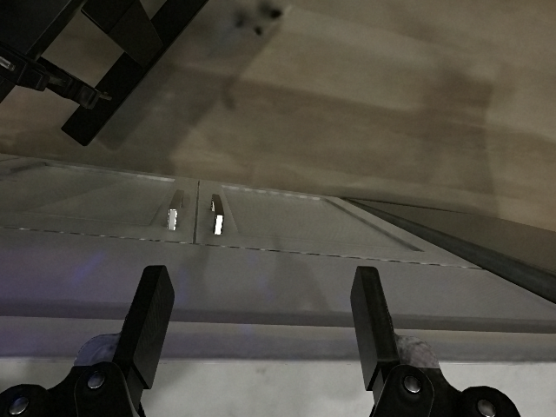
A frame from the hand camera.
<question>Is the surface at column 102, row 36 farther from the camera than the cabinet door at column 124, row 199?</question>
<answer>Yep</answer>
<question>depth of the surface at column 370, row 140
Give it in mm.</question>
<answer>1166</answer>
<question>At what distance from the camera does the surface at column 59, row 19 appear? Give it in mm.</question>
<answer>254</answer>
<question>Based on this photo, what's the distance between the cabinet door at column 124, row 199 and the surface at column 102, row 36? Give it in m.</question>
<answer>0.591</answer>
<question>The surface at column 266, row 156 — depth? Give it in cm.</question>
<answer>110.4</answer>
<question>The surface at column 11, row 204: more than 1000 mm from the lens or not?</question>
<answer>Nope</answer>
